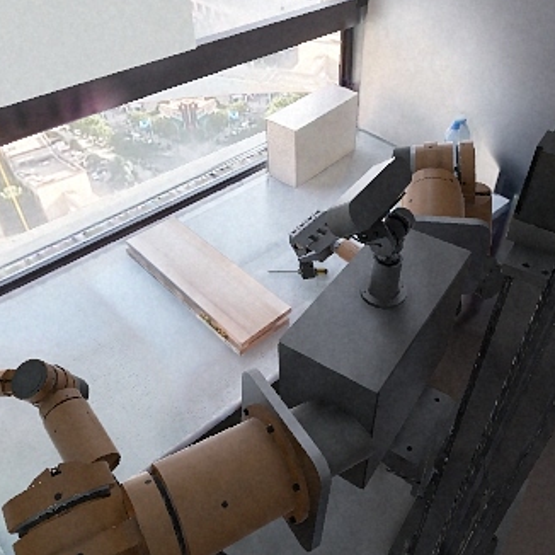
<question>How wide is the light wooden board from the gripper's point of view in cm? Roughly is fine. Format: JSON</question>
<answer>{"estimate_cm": 18}</answer>
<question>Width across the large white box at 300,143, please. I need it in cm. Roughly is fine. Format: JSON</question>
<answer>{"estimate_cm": 27}</answer>
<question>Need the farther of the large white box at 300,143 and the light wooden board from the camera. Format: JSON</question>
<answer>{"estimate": "large white box"}</answer>
